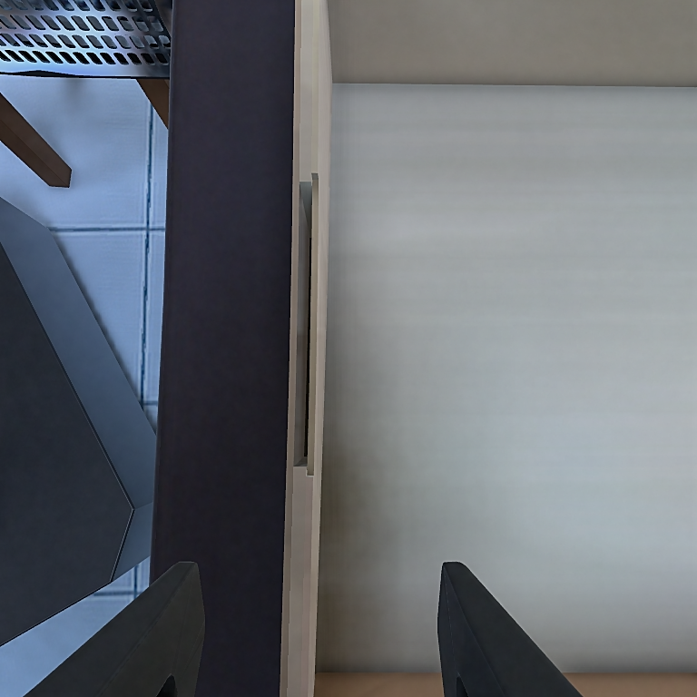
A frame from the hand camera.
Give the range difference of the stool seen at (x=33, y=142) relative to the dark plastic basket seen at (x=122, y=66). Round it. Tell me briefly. That's about 12 inches.
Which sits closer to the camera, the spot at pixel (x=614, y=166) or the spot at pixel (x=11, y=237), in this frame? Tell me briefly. The nearer one is the spot at pixel (x=614, y=166).
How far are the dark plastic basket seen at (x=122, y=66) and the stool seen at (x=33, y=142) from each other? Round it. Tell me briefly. Around 16 inches.
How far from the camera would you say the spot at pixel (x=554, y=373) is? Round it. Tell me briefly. I'd say 7 inches.
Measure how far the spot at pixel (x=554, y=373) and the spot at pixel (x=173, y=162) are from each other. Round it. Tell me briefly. Roughly 6 inches in a straight line.
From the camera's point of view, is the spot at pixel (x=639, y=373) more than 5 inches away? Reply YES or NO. YES
